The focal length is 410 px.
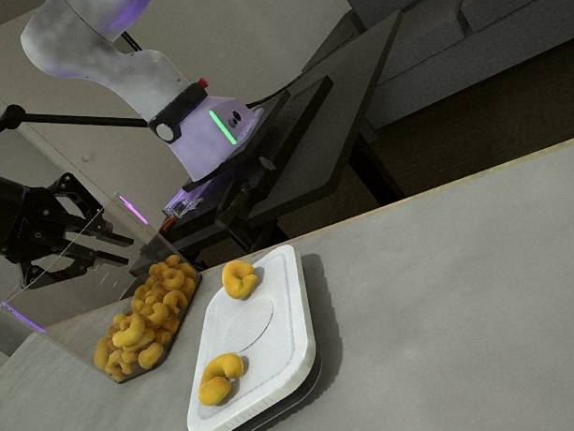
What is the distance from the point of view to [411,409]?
219 millimetres

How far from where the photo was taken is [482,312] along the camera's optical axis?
233 millimetres

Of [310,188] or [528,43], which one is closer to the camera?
[310,188]

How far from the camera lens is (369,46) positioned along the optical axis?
3.276 feet

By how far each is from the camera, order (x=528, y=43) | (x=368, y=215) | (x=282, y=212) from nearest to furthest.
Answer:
1. (x=368, y=215)
2. (x=282, y=212)
3. (x=528, y=43)

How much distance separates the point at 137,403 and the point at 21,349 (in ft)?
2.334

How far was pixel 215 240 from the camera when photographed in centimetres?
73.7

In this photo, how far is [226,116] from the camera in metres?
0.810

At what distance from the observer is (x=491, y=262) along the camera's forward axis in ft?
0.835

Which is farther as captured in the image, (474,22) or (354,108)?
(474,22)

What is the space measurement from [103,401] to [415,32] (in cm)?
203.5

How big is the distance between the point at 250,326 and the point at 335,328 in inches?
2.63

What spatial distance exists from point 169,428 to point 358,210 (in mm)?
1720

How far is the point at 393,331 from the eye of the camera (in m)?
0.266

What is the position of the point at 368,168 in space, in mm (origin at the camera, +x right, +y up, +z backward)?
(254, 148, -1291)

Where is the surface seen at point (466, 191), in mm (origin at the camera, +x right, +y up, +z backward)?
(139, 19, -320)

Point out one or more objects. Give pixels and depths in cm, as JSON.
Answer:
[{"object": "puff", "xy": [215, 391], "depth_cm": 26.6}, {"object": "clear container", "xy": [125, 309], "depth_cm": 42.5}]

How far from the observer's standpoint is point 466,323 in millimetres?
235
